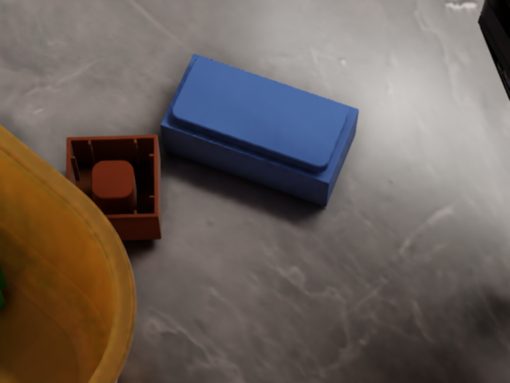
Depth estimate for the blue toy brick at pixel 216,111, please. A rough figure will do. 51 centimeters
From the image, estimate how long the blue toy brick at pixel 216,111 really is. A rough figure will do. 6 centimeters
I'd like to know the width of the blue toy brick at pixel 216,111. A rough figure will do. 4 centimeters
